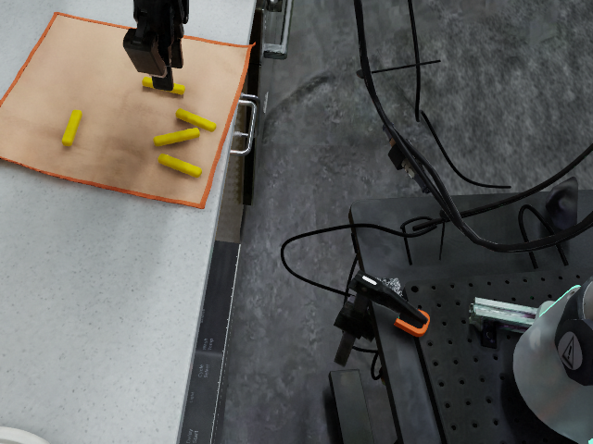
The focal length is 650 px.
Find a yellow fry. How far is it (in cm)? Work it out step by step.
Pixel: (179, 134)
Edge pixels: (154, 141), (199, 132)
Span in pixels = √((199 - 154)² + (141 - 132)²) = 46 px
Physical span ≈ 5.4 cm
Depth = focal length × physical span / span in pixels = 650 × 5.4 / 46 = 76.3 cm
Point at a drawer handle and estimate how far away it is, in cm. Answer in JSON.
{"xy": [253, 120], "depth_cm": 95.5}
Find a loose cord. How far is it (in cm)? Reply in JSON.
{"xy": [521, 220], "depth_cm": 86.6}
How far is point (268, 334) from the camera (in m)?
1.597
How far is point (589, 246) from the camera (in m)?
0.916
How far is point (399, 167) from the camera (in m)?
0.536
